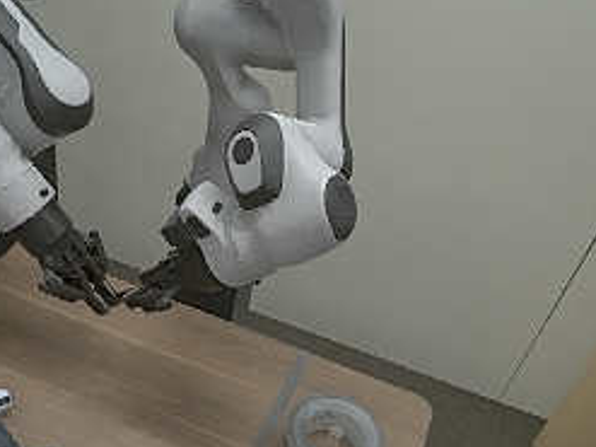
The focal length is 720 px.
### Guess how far the spot at pixel (22, 370) is from the lens.
1.02 m

### Say the depth of the spot at pixel (206, 155).
1.34 m

### Compute the depth of the spot at pixel (56, 56) in camera coordinates.
0.92 m

### Of the spot at pixel (218, 225) and the spot at pixel (469, 443), which is a longer way from the camera?
the spot at pixel (469, 443)

### Please compute the straight-line distance between the spot at pixel (56, 56) and the spot at pixel (206, 155).
0.45 m

### The spot at pixel (505, 409) is how far from the camera?
2.32 m

### Estimate how far from the lens the spot at pixel (483, 419) is.
2.27 m

### Give me the direct distance from the spot at pixel (469, 443) to the spot at pixel (22, 370).
1.55 m

